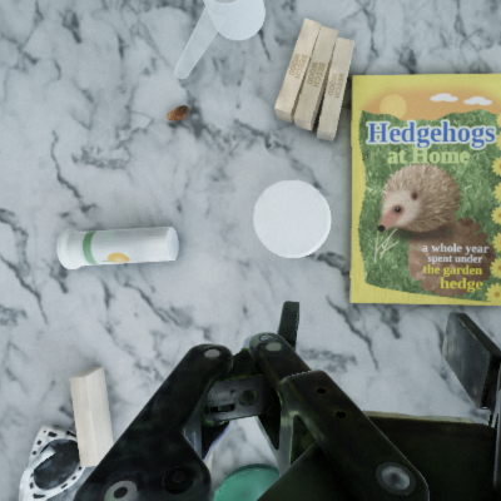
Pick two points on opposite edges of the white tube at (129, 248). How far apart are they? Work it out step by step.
Real size ≈ 2.8 cm
Opposite edges: (128, 229), (130, 262)
Size in pixels = √((130 − 128)² + (262 − 229)²) = 33 px
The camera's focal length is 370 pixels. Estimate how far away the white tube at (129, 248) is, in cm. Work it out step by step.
Depth = focal length × real size / size in pixels = 370 × 2.8 / 33 = 31.4 cm
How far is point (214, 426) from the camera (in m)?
0.11
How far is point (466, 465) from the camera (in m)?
0.08
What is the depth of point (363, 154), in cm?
30.7
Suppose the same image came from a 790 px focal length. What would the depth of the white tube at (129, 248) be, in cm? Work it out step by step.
Depth = focal length × real size / size in pixels = 790 × 2.8 / 33 = 67.0 cm
